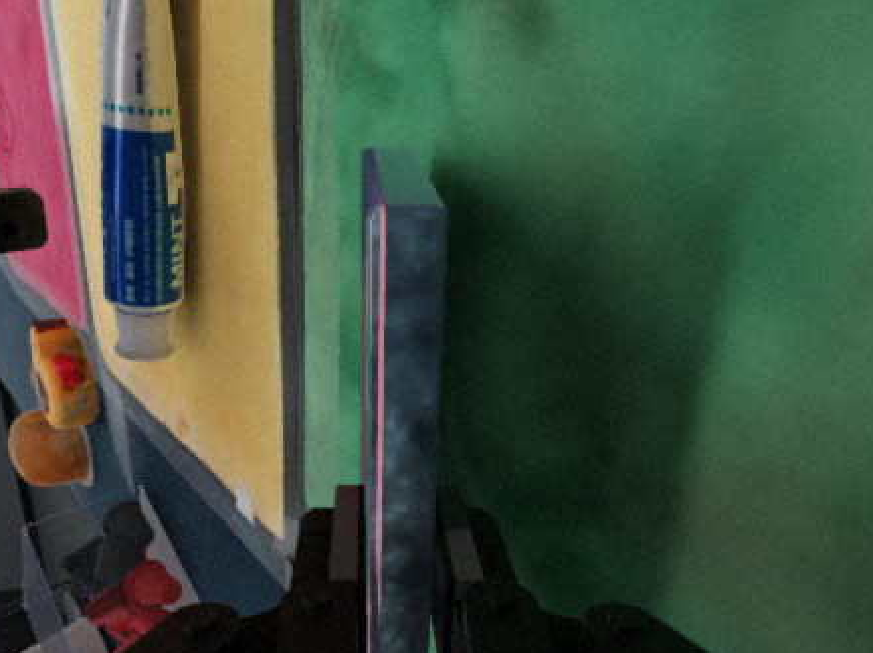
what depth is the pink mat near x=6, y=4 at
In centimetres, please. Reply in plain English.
In this image, the depth of the pink mat near x=6, y=4 is roughly 54.0 cm.

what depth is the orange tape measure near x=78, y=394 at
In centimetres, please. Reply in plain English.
In this image, the depth of the orange tape measure near x=78, y=394 is roughly 56.7 cm.

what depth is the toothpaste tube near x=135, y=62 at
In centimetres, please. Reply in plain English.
In this image, the depth of the toothpaste tube near x=135, y=62 is roughly 29.8 cm.

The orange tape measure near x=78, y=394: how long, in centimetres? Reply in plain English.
The maximum extent of the orange tape measure near x=78, y=394 is roughly 8.8 cm.

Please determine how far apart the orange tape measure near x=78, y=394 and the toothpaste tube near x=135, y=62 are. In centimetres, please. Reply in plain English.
The distance from the orange tape measure near x=78, y=394 to the toothpaste tube near x=135, y=62 is 32.3 cm.

